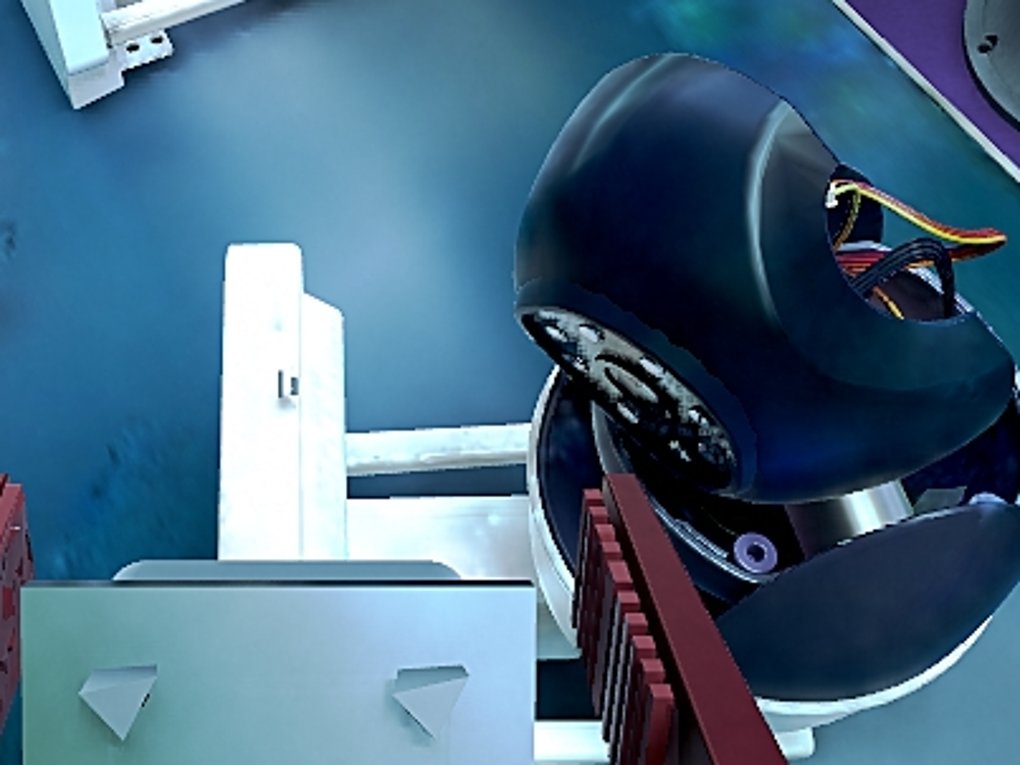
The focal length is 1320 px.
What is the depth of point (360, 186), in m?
0.528
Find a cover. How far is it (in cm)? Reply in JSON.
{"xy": [742, 300], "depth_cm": 22.3}
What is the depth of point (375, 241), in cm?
51.4
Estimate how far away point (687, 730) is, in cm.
13.0
